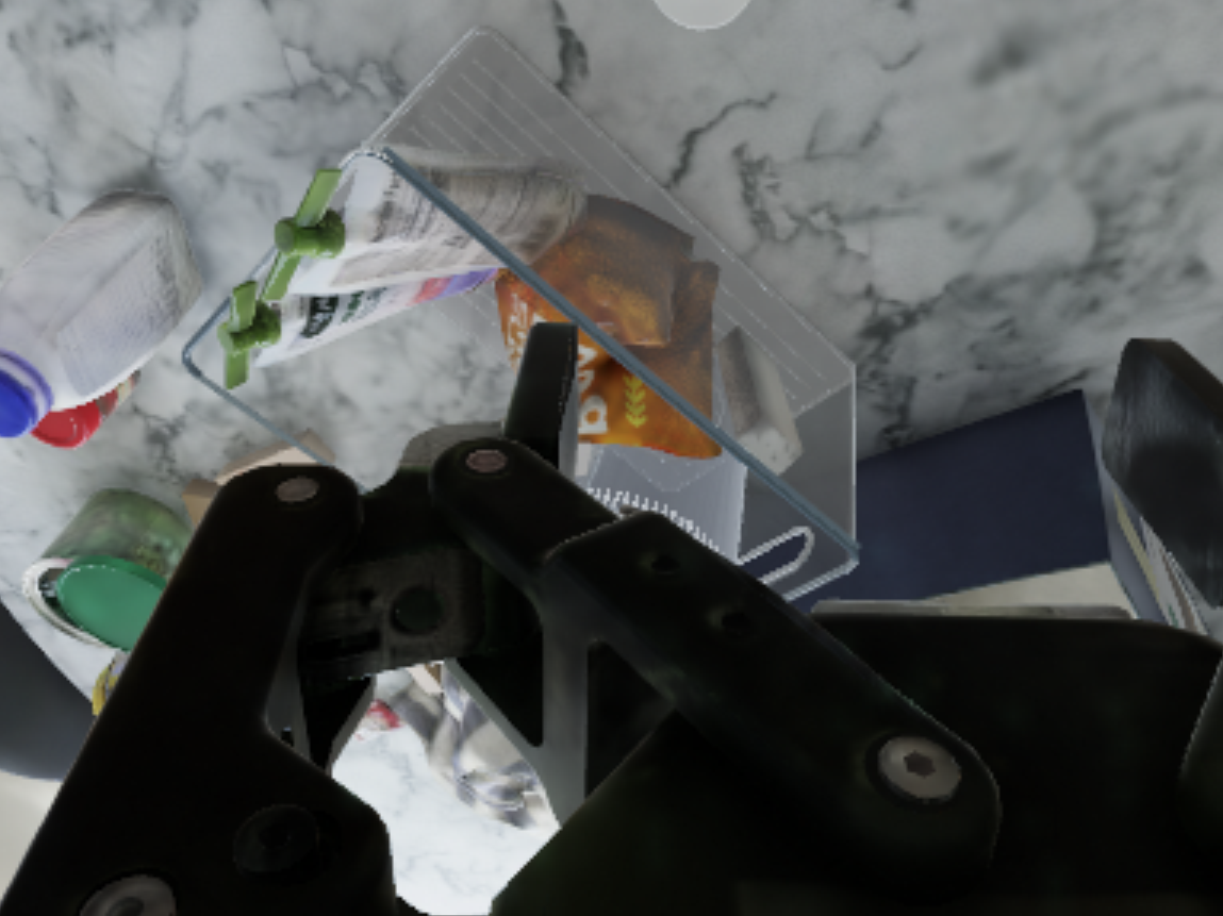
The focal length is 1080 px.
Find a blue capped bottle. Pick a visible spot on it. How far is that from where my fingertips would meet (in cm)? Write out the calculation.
Where the fingertips would meet: pixel (839, 355), depth ≈ 17.1 cm
Blue capped bottle: pixel (78, 272), depth ≈ 48.6 cm
Ahead = object depth - fingertip depth = 48.6 - 17.1 = 31.5 cm
Right of the fingertips ≈ -29.0 cm
Down from the fingertips ≈ -3.2 cm
Distance = √(ahead² + right² + down²) = √(31.5² + (-29.0)² + (-3.2)²) = 42.9 cm
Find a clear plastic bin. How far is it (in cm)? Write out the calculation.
Location: (678, 346)
Edge pixels: (399, 105), (855, 510)
Size in pixels = √((855 - 399)² + (510 - 105)²) = 610 px
Real size ≈ 24.3 cm
Distance = focal length × real size / size in pixels = 1080 × 24.3 / 610 = 43.0 cm
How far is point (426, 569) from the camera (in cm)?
11.1
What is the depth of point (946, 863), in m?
0.068
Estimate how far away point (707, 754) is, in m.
0.081
